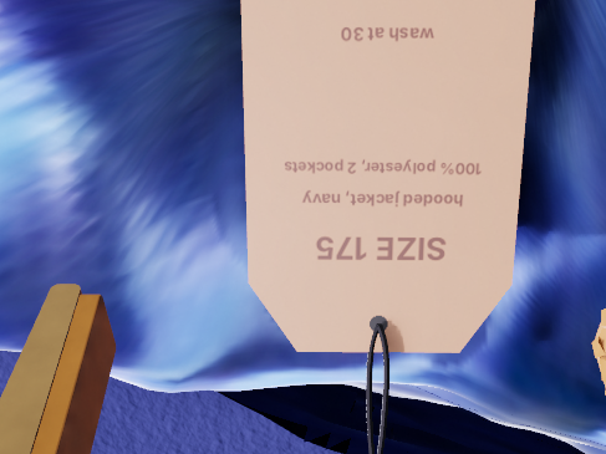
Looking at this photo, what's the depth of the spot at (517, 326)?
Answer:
Depth: 21.3 cm.
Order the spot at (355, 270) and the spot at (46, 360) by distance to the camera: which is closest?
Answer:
the spot at (46, 360)
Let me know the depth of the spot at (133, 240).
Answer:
19.6 cm.
